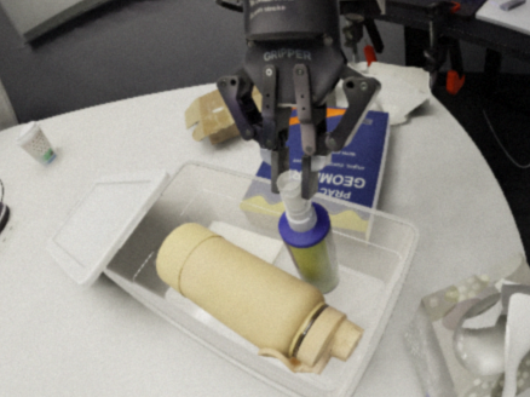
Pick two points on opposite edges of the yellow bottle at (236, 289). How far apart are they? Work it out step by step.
Real size ≈ 8.8 cm
Endpoints: (220, 321), (255, 255)
Size in pixels = √((255 - 220)² + (321 - 255)²) = 75 px
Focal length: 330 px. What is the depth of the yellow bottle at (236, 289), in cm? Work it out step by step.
Depth = focal length · real size / size in pixels = 330 · 8.8 / 75 = 38.7 cm
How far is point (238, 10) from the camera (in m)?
0.291
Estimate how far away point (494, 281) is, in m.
0.213
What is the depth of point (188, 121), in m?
0.667
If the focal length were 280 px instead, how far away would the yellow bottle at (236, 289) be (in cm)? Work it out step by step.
Depth = focal length · real size / size in pixels = 280 · 8.8 / 75 = 32.9 cm
